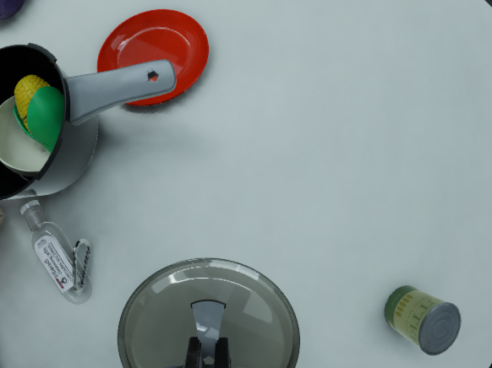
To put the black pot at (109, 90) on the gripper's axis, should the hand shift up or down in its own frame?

up

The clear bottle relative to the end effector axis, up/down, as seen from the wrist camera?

34 mm up

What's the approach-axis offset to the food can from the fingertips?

16 mm

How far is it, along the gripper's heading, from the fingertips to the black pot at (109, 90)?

34 mm

